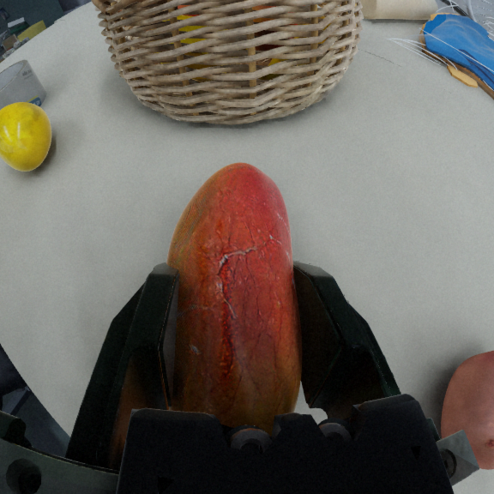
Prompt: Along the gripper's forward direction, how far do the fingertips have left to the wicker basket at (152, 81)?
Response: about 3.8 in

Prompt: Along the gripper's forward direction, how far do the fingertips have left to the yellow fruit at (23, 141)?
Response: about 3.1 in

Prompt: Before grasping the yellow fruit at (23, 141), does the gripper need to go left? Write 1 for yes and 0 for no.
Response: 1

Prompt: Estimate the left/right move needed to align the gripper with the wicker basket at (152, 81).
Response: 1.9 in to the left

